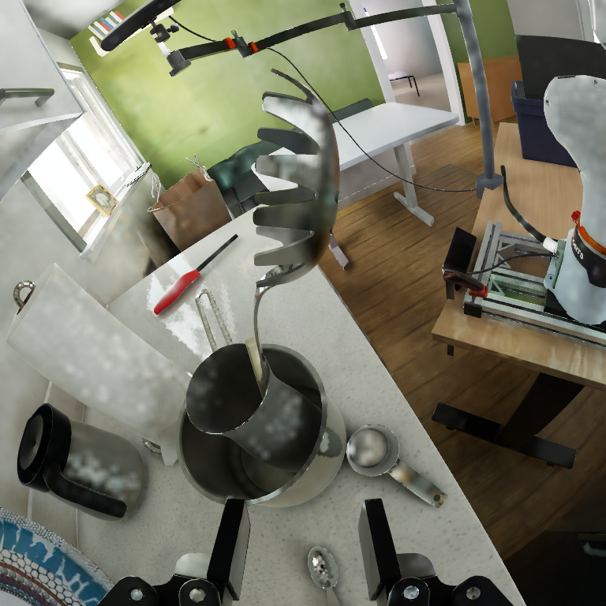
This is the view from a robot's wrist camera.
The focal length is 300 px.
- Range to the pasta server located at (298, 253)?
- 4.4 inches.
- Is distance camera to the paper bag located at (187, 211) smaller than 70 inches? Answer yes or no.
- Yes.
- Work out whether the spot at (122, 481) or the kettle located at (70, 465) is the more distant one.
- The spot at (122, 481).
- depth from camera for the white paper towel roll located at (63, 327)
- 9.6 inches.
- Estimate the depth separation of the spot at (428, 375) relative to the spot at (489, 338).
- 29.1 inches.
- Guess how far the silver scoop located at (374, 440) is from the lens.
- 11.4 inches.
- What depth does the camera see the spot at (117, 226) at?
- 46.7 inches.
